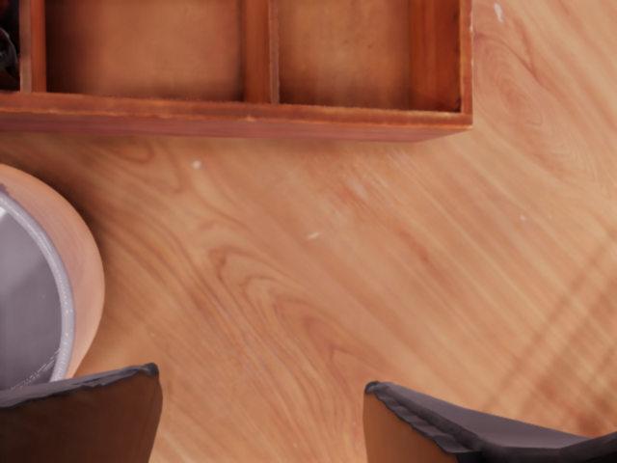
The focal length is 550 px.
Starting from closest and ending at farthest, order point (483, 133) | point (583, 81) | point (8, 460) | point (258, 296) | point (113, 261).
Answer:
1. point (8, 460)
2. point (113, 261)
3. point (258, 296)
4. point (483, 133)
5. point (583, 81)

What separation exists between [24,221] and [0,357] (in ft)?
0.316

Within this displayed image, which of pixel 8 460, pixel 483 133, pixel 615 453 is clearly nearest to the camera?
pixel 615 453

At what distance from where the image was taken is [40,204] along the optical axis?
6.51 inches

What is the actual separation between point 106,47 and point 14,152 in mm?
56

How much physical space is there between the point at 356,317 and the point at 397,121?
102 millimetres

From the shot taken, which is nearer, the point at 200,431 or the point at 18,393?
the point at 18,393

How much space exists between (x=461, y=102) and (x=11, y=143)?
7.31 inches

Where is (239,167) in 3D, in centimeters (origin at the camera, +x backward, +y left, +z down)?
(-25.2, 3.2, -2.9)

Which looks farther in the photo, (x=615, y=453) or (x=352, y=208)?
(x=352, y=208)

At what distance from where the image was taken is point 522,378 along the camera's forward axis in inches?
12.19

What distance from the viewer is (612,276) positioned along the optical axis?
0.331 meters

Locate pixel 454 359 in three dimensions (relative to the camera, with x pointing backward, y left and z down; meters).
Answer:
(-0.294, -0.078, 0.068)

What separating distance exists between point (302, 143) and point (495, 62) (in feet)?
0.397

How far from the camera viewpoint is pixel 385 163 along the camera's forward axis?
0.277m

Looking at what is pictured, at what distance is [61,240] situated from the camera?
158mm

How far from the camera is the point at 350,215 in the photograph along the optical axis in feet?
0.889

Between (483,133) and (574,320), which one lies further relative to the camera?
(574,320)

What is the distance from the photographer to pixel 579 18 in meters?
0.317

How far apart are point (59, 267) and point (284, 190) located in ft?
0.419

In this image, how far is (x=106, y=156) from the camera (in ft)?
0.761

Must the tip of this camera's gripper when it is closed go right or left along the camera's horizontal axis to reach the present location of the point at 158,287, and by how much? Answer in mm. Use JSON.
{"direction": "left", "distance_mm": 57}

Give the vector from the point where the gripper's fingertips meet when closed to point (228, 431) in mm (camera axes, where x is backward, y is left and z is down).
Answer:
(-145, 28, 66)

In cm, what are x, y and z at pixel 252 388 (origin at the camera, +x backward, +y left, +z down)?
(-25.6, 2.6, 7.3)

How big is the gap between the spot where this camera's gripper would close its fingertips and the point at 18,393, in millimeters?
49

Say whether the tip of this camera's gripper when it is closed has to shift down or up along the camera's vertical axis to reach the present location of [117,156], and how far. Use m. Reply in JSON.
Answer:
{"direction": "up", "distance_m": 0.058}

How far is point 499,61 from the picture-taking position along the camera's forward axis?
299 millimetres
